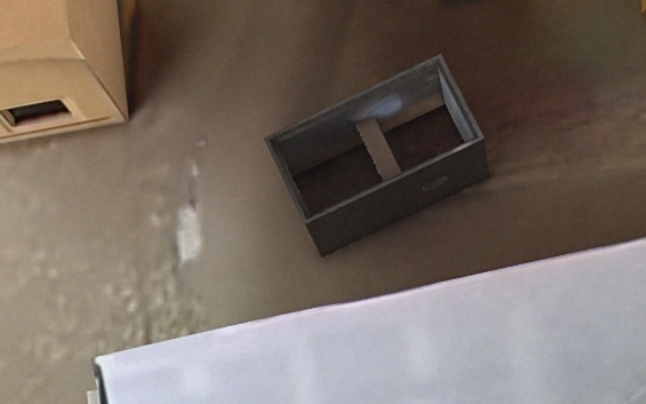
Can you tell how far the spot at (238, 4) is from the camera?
approximately 7.1 ft
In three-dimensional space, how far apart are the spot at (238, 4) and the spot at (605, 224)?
approximately 1.7 ft
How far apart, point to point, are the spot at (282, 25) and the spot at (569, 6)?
approximately 1.1 ft
